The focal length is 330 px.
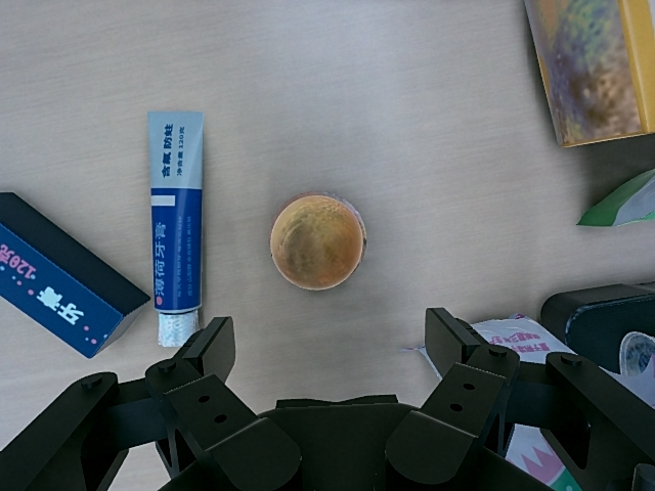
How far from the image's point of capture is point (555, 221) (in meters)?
0.274

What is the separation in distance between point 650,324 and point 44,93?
54.1 centimetres

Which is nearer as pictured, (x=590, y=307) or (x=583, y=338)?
(x=590, y=307)

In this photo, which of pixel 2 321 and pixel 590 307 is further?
pixel 2 321

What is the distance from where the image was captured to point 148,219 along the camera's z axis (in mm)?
277

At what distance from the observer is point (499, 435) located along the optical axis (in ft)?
0.263

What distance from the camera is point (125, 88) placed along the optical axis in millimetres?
258

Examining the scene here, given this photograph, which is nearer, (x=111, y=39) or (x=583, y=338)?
(x=111, y=39)

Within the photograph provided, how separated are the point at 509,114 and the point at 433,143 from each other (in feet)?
0.205

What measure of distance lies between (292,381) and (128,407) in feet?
0.751

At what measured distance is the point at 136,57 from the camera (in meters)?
0.253

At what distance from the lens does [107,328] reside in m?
0.251

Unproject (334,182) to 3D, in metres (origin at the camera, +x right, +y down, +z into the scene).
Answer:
(0.005, -0.052, 0.270)

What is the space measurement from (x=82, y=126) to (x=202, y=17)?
0.423ft

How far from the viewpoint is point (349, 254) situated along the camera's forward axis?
23.0cm

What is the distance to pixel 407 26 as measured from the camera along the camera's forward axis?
24.7 centimetres

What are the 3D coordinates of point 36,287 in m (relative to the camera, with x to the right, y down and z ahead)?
(-0.218, 0.032, 0.245)
